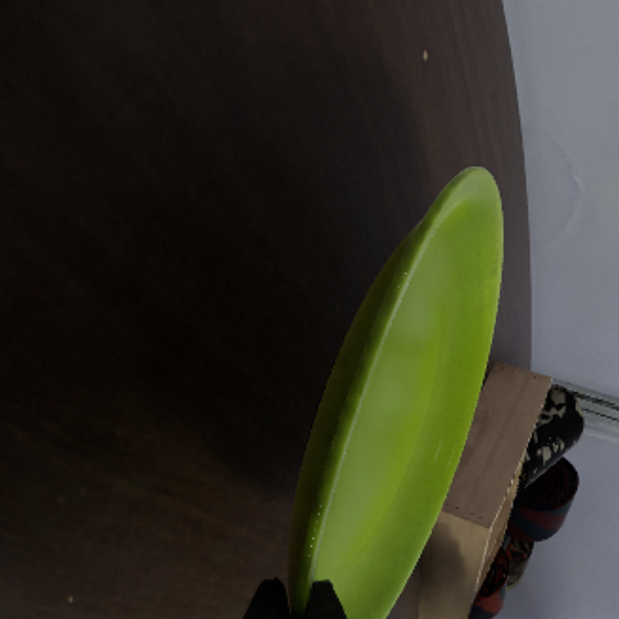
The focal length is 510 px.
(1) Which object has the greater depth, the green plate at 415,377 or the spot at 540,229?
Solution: spot at 540,229
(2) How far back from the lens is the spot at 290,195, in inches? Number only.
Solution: 5.6
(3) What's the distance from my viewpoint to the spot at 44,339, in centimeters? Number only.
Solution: 8.8
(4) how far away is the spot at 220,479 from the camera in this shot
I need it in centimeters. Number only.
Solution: 14.2
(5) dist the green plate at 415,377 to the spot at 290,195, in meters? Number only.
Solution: 0.068
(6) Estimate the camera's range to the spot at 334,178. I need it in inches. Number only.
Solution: 6.2
